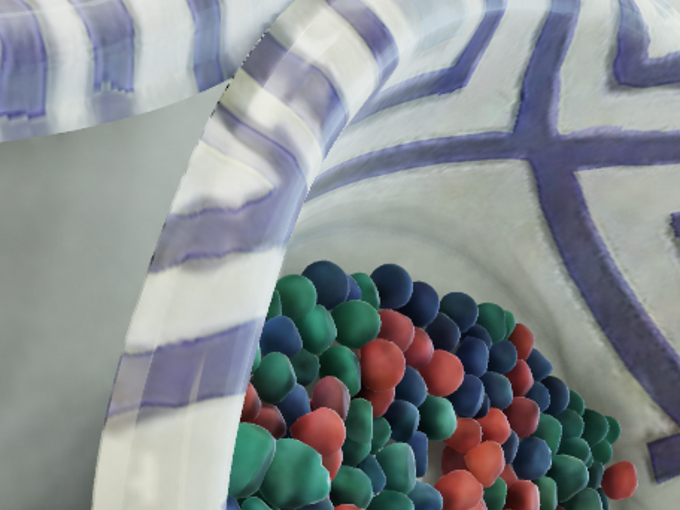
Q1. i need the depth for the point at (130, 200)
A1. It's about 13.5 cm away.

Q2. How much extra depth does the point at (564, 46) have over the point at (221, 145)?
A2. Something like 5.1 cm.

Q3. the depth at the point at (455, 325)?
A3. I'd say 16.2 cm.

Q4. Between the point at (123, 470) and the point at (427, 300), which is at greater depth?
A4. My answer is the point at (427, 300).

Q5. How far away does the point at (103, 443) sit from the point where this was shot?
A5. 8.4 cm.

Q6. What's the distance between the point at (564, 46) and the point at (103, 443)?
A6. About 8.3 cm, straight-line.

